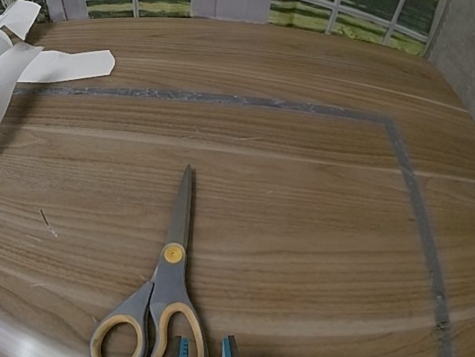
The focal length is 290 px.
Relative to my fingers, pixel x=418, y=250 is on my right.
The left-right offset of pixel x=371, y=244 with respect to the end effector is 6 inches right.
To reach pixel x=130, y=315, the hand has to go left.
In this image, the depth of pixel x=371, y=244 is roughly 9 inches.
